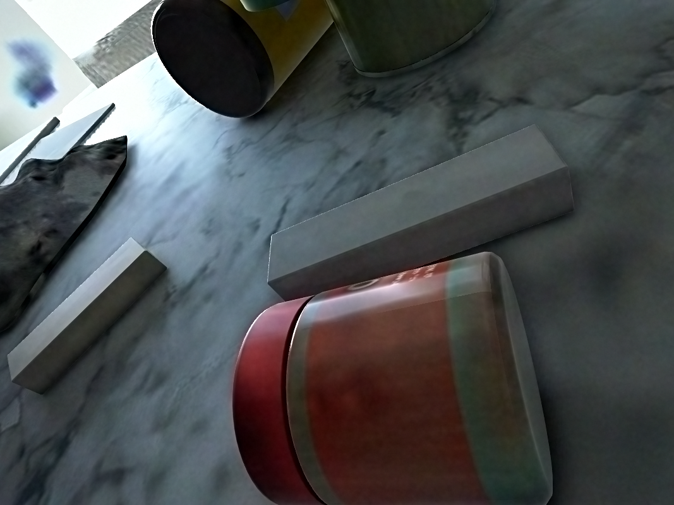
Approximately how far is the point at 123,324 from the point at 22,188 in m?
0.178

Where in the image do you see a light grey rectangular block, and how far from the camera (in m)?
(312, 263), 0.136 m

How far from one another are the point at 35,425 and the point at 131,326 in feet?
0.174

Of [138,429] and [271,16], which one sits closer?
[138,429]

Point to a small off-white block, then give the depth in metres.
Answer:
(40, 358), 0.188 metres

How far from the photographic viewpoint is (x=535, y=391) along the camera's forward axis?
90mm

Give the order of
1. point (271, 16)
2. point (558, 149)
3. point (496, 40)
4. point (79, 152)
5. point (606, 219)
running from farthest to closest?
point (79, 152)
point (271, 16)
point (496, 40)
point (558, 149)
point (606, 219)

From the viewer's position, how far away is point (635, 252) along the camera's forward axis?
108mm

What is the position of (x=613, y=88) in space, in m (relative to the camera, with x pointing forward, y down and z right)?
(0.147, -0.057, 0.096)

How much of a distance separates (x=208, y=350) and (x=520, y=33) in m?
0.194

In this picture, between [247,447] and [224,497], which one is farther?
[224,497]

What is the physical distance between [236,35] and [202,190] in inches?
3.40

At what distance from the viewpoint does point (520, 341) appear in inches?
3.42

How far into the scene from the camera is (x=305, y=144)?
22.7 centimetres

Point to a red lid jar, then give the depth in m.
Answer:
(460, 370), 0.064 m

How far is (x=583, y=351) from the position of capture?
0.325ft

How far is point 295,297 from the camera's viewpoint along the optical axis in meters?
0.146

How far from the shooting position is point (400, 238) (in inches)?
5.05

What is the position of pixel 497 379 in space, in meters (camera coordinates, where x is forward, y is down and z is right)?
(0.062, 0.018, 0.023)

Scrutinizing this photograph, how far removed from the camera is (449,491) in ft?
0.224
